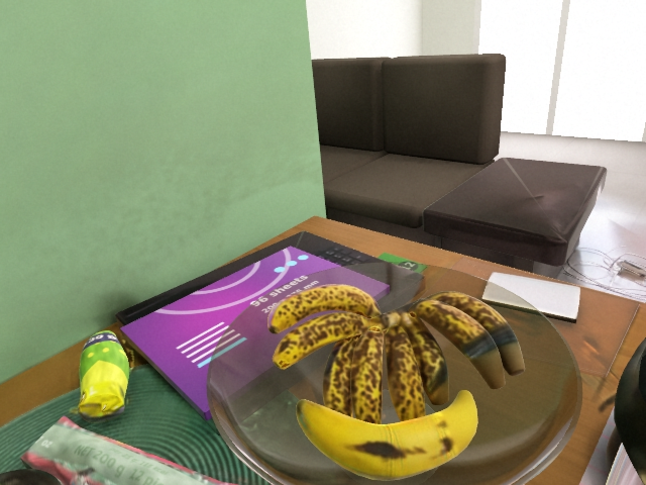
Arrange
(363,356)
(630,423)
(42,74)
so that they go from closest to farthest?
1. (630,423)
2. (363,356)
3. (42,74)

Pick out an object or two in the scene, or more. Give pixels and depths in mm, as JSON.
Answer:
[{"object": "yellow banana", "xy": [449, 432], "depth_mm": 345}]

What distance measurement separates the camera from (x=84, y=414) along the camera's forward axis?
0.451m

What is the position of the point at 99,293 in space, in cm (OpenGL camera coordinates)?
(-30.7, -7.0, -61.4)

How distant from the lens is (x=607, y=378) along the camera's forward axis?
46.5 cm

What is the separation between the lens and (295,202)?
2.867 ft

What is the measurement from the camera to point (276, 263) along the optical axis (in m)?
0.693

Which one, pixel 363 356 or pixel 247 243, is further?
pixel 247 243

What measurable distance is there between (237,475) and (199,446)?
55 mm

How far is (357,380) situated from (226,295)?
270 millimetres

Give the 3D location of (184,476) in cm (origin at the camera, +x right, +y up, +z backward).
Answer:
(-11.3, -19.1, -36.6)

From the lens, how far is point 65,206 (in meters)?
0.555

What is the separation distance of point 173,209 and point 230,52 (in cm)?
25.7

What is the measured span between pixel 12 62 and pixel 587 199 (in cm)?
181.7

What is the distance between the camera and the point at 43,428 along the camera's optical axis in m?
0.469

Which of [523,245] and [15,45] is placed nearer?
[15,45]

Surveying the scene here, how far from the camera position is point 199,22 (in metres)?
0.636

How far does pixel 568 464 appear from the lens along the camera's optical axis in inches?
15.11
